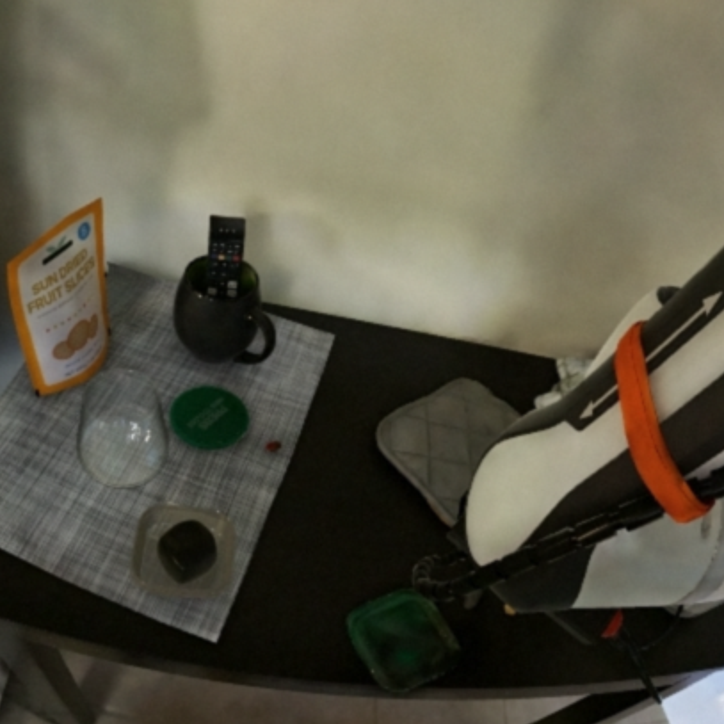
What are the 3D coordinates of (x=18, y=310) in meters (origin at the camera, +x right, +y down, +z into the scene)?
(-0.327, -0.047, 0.497)

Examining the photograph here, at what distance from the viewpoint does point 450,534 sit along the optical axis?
384 millimetres

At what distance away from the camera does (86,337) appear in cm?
59.2

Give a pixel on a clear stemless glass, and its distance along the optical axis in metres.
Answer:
[132,458], 0.488 metres

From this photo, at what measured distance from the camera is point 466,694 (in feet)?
1.804

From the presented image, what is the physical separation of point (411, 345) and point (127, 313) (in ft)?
1.269

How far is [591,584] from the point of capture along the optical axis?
0.243 meters

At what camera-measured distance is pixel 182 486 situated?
561mm

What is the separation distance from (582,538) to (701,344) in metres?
0.080

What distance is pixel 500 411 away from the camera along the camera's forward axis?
29.56 inches

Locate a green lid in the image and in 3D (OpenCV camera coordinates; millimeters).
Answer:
[225,411], at (-150, 56, 637)

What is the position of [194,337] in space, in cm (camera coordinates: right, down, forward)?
(-18.6, -2.7, 63.9)

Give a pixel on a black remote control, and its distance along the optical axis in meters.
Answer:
(228, 249), 0.641 meters

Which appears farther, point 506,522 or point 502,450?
point 502,450

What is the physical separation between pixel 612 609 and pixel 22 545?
0.490m

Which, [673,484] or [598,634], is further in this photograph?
[598,634]

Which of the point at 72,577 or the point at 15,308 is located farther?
the point at 15,308

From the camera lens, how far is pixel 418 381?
2.534 ft

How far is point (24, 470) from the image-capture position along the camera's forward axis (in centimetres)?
51.3

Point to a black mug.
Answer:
(194,315)

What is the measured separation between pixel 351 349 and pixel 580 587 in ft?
1.854
